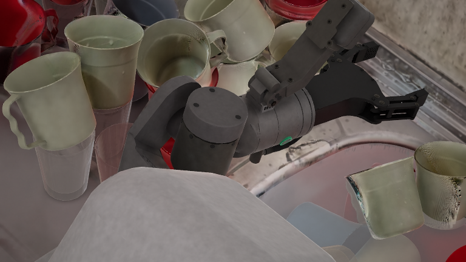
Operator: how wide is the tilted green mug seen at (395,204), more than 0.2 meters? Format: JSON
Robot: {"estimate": false}
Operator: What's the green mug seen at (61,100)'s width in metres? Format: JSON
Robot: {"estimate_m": 0.10}
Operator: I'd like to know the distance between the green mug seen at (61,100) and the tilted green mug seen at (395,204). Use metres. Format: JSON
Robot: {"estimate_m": 0.41}
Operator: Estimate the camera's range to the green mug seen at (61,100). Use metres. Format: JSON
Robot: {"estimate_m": 1.47}
